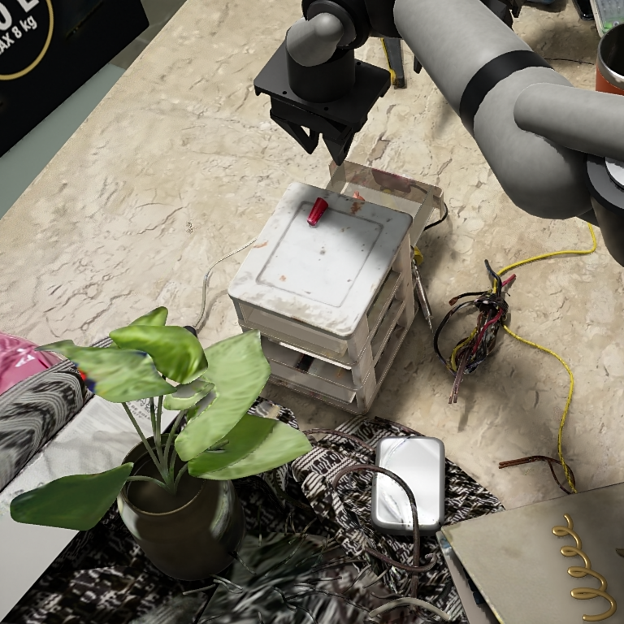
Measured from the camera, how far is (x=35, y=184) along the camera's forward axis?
1294 mm

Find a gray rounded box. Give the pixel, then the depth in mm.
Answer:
(430, 457), 1002 mm

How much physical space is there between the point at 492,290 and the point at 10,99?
0.887 meters

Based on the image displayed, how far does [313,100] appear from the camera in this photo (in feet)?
2.983

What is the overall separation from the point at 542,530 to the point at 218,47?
75.1 cm

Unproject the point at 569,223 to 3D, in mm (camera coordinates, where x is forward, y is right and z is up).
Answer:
(1169, 275, 94)

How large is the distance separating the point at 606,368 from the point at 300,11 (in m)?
0.624

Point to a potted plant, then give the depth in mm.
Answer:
(169, 474), 957 mm

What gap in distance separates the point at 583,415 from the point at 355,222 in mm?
288

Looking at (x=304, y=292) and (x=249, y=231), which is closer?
(x=304, y=292)

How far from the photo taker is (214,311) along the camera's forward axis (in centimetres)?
116.5

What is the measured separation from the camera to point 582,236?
3.799ft

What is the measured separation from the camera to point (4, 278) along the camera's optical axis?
48.21 inches

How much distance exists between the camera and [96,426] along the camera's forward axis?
1.004 m

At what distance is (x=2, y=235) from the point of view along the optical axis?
1.258m

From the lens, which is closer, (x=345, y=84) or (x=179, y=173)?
(x=345, y=84)

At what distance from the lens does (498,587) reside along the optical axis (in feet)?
2.972

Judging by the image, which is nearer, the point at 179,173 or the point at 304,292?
the point at 304,292

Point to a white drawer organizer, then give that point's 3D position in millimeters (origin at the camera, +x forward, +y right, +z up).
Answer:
[344, 335], at (950, 28, -21)

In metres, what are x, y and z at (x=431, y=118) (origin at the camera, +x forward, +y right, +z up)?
(1.272, 0.139, 0.225)
